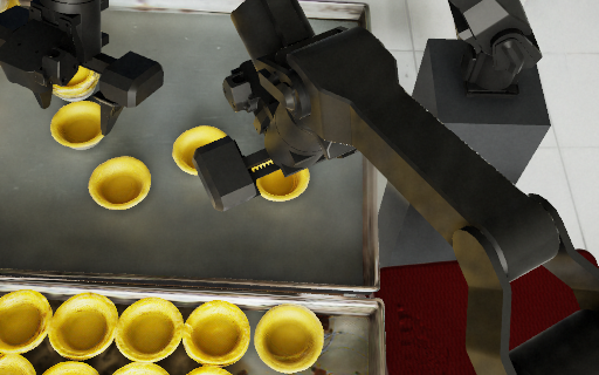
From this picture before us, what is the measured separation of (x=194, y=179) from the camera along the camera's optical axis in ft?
2.465

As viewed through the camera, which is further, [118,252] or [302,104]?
[118,252]

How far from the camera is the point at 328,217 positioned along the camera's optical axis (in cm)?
73.3

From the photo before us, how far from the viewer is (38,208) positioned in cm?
72.6

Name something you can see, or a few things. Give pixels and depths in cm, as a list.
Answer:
- yellow tart shell [70,133]: 77.3 cm

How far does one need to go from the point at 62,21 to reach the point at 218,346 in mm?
341

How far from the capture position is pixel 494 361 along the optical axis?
1.146 ft

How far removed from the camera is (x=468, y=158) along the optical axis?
0.391 m

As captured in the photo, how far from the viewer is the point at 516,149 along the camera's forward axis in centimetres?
87.7

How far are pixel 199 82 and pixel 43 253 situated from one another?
273mm

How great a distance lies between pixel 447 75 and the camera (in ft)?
2.846

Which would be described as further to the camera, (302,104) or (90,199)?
(90,199)

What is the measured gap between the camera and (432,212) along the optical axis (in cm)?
39.4

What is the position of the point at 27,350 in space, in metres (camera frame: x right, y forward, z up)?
(-0.251, 0.621, -0.151)

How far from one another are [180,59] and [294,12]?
0.345 metres

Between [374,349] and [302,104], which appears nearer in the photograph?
[302,104]

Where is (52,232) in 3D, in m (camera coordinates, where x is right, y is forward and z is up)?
(-0.262, 0.711, -0.048)

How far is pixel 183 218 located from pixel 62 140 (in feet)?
0.540
